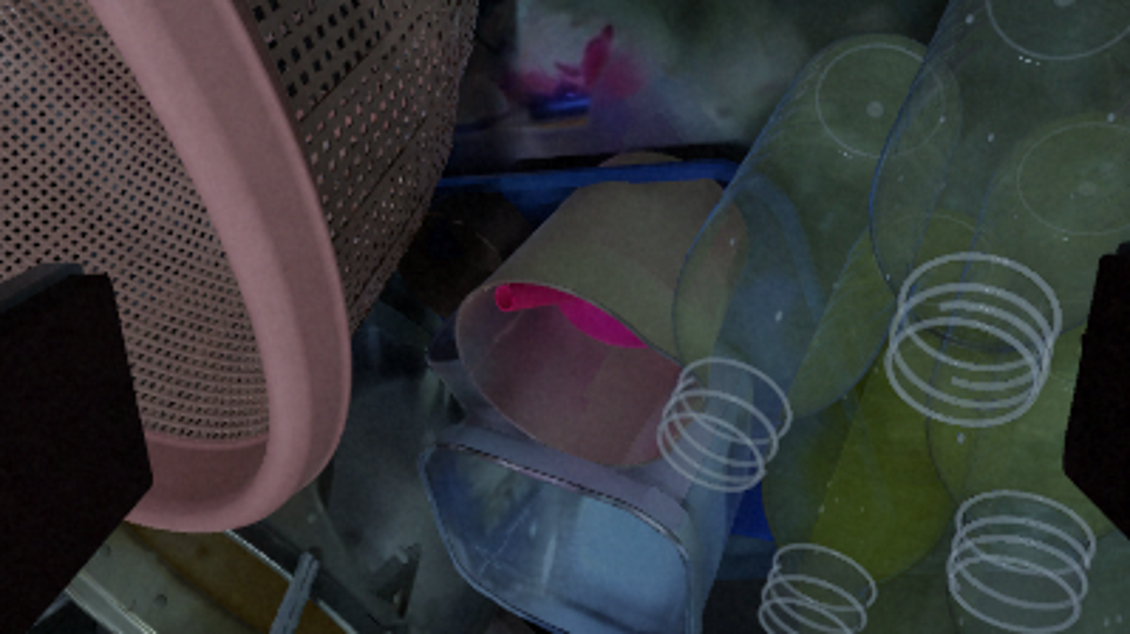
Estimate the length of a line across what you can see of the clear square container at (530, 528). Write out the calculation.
Real span ≈ 14.4 cm
Opposite edges: (427, 498), (713, 583)
Apparent span = √((713 − 427)² + (583 − 498)²) = 298 px
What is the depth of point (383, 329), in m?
0.54
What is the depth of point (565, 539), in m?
0.52
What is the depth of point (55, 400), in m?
0.07
